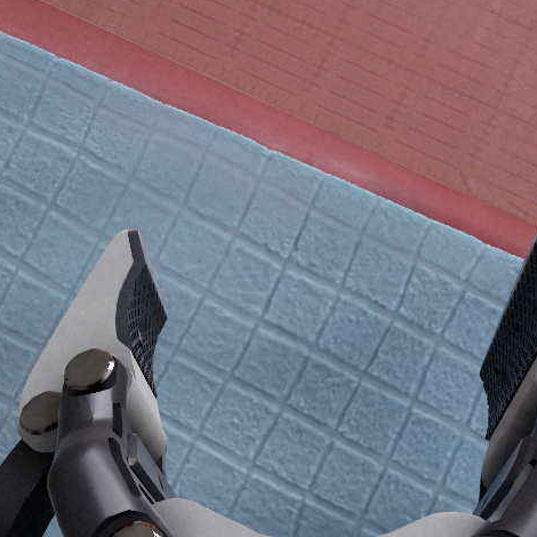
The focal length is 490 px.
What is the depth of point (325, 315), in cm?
27.2
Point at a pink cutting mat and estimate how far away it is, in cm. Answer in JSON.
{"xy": [200, 103], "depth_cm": 28.4}
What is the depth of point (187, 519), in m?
0.067
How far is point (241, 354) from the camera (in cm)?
27.2
